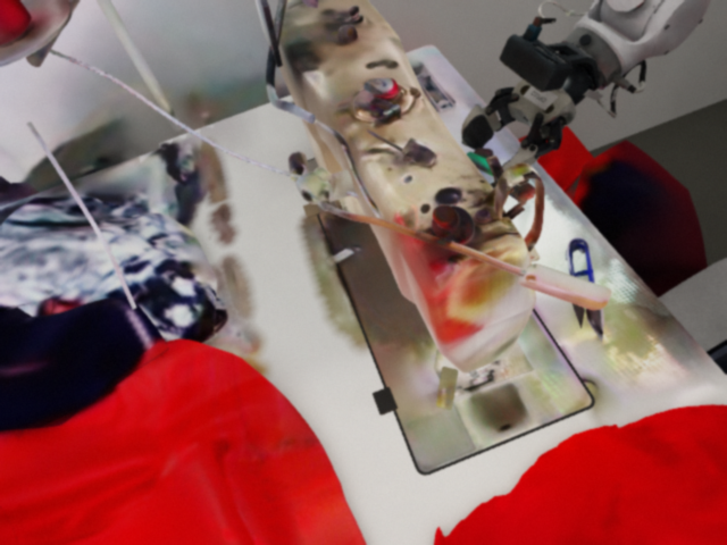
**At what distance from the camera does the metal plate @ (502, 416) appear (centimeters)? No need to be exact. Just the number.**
48

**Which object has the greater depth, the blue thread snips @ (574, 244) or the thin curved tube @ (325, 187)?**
blue thread snips

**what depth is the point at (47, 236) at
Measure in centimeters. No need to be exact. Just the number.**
67

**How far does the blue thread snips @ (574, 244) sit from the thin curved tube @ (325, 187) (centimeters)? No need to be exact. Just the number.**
31

